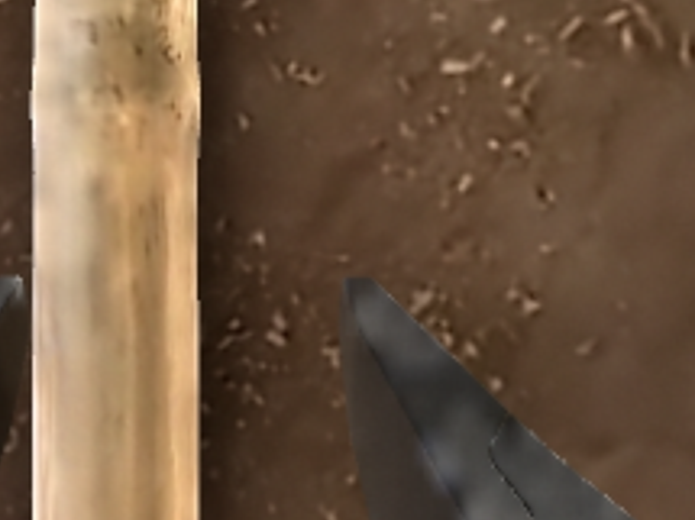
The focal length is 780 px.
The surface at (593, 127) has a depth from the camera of 17 centimeters.
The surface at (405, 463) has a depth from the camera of 9 centimeters.
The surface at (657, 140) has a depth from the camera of 17 centimeters.
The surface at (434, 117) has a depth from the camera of 17 centimeters.
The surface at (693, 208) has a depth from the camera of 17 centimeters.
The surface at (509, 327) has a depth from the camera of 18 centimeters.
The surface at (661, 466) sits 18 centimeters from the camera.
